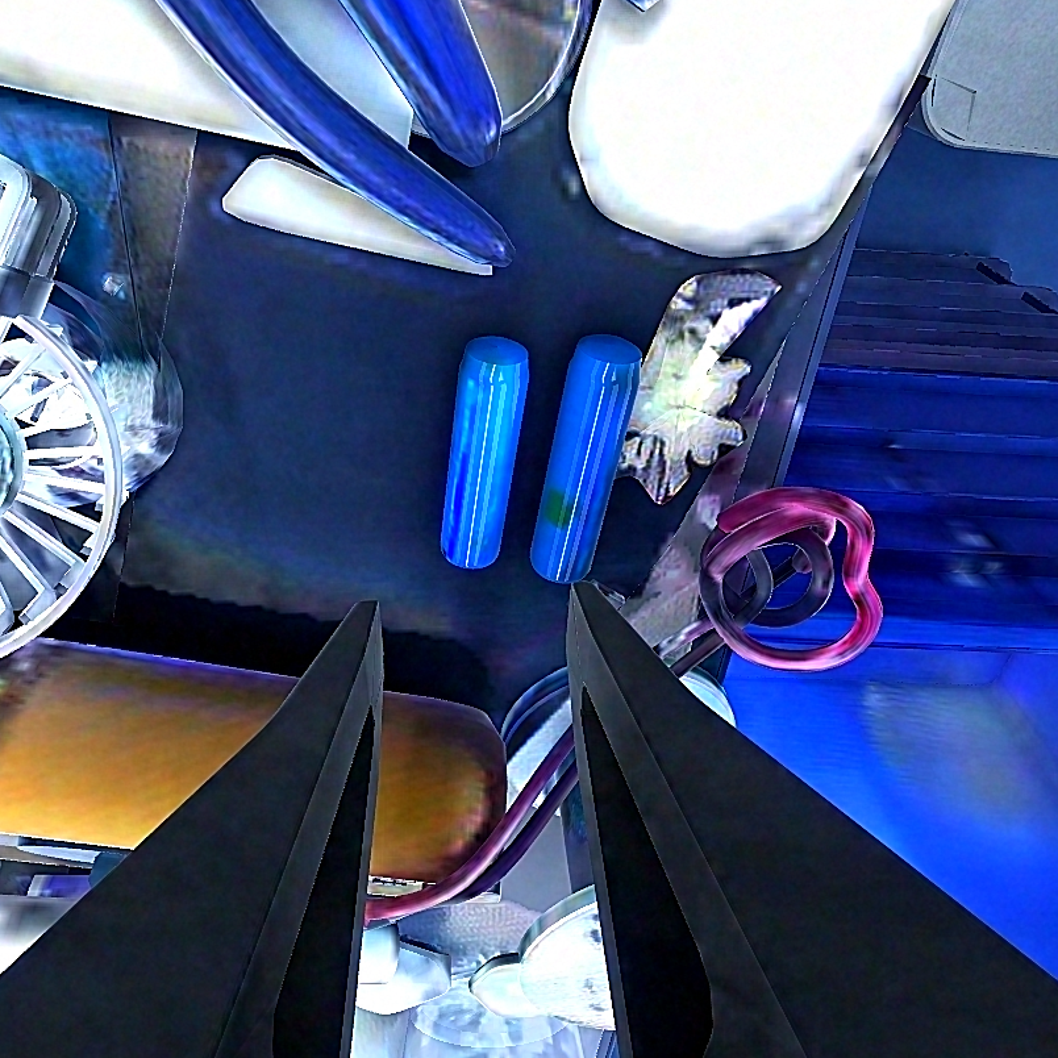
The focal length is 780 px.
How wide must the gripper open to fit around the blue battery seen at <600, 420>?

about 14 mm

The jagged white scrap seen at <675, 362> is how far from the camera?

about 158 mm

